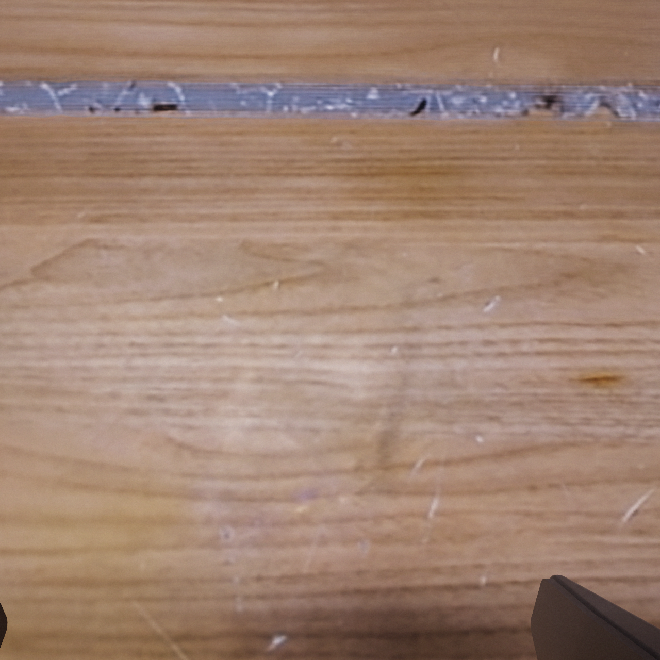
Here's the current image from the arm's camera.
how far away is the point at <133, 142> from the camera in this shot
34.2 centimetres
Is the point at <540, 270> less than 20 centimetres from the camera?
No
What is the depth value of the point at <278, 527>?
26.4 centimetres
Measure how far the point at <625, 462> and the point at <278, 527> are from each other.
12.2 centimetres
I'd like to know which is nearer the camera: the point at <625, 462> or the point at <58, 180>.
The point at <625, 462>
From the camera, how far is the point at <414, 455>?
27.7 centimetres
the depth at the point at <421, 499>?
26.9 centimetres
